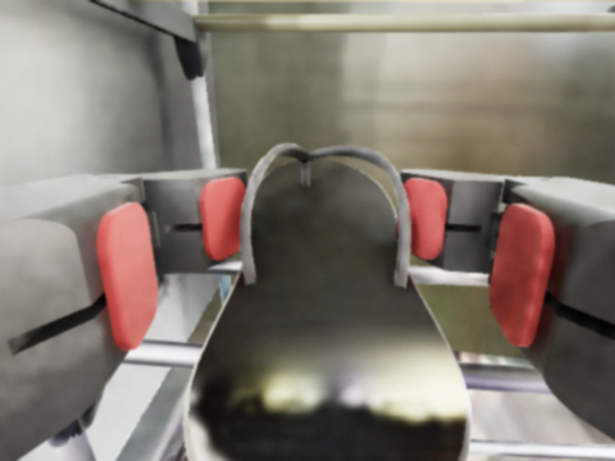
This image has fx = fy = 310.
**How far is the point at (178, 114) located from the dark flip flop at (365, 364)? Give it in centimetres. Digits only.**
32.0

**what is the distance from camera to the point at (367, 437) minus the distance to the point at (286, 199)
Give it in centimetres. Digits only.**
-13.6

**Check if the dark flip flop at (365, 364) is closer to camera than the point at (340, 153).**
Yes

